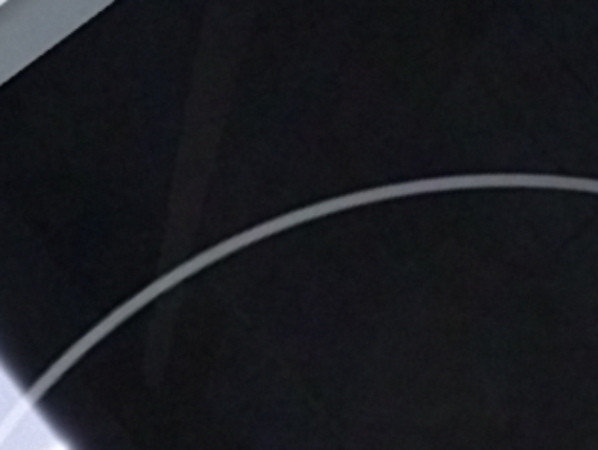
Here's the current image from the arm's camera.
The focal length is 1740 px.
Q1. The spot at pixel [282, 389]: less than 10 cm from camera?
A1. no

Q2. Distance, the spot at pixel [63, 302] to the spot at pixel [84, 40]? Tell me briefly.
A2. 2.2 cm

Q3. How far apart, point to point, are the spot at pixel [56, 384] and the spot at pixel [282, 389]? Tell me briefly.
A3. Straight line: 1.8 cm.

